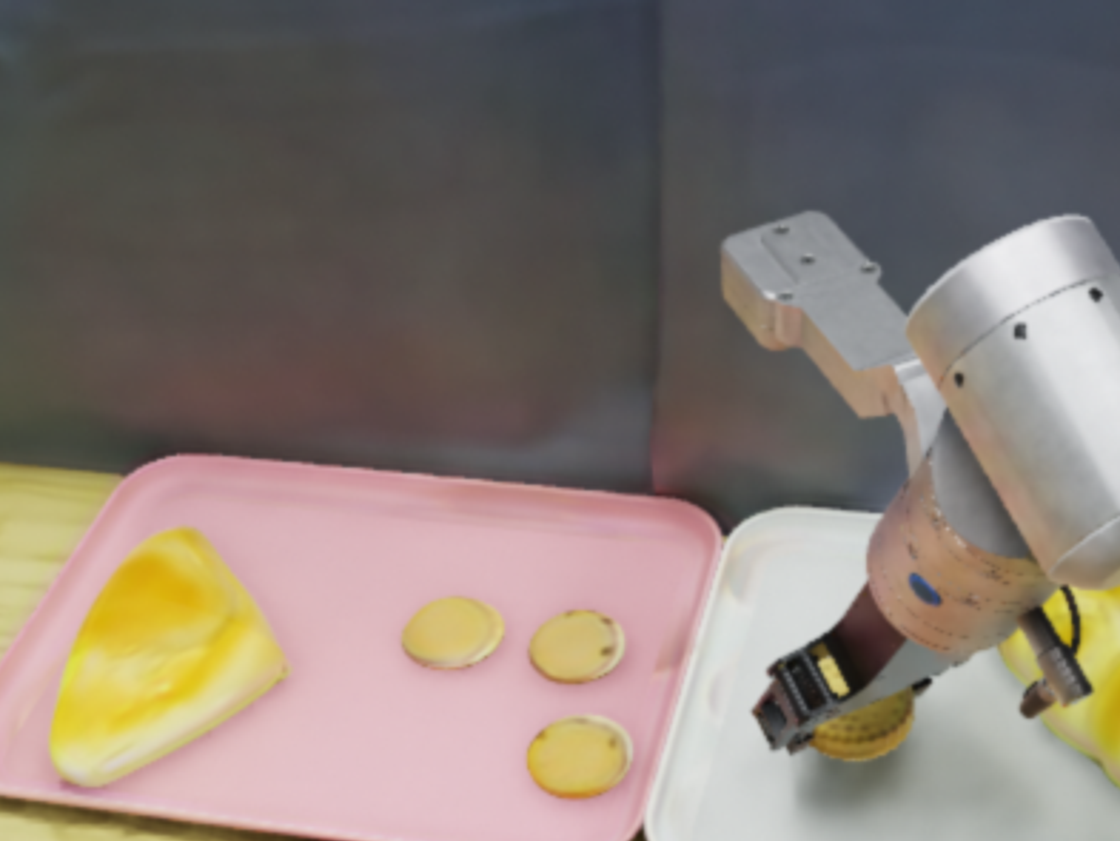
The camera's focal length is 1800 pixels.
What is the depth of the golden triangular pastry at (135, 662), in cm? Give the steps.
Real size ≈ 10.1 cm
Opposite edges: (51, 719), (245, 590)
Apparent size = √((245 - 51)² + (719 - 590)²) = 233 px
Depth = focal length · real size / apparent size = 1800 · 10.1 / 233 = 78.0 cm
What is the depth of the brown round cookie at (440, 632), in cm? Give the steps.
Real size ≈ 4.6 cm
Opposite edges: (402, 632), (504, 632)
Apparent size = 504 - 402 = 102 px
Depth = focal length · real size / apparent size = 1800 · 4.6 / 102 = 81.2 cm
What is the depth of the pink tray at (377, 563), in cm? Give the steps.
Real size ≈ 30.4 cm
Opposite edges: (34, 609), (681, 692)
Apparent size = √((681 - 34)² + (692 - 609)²) = 652 px
Depth = focal length · real size / apparent size = 1800 · 30.4 / 652 = 83.9 cm
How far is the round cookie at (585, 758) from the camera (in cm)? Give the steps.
Real size ≈ 4.3 cm
Opposite edges: (527, 758), (631, 758)
Apparent size = 631 - 527 = 104 px
Depth = focal length · real size / apparent size = 1800 · 4.3 / 104 = 74.4 cm
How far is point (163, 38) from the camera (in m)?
0.740
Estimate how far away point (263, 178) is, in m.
0.785
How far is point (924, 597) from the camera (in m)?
0.545
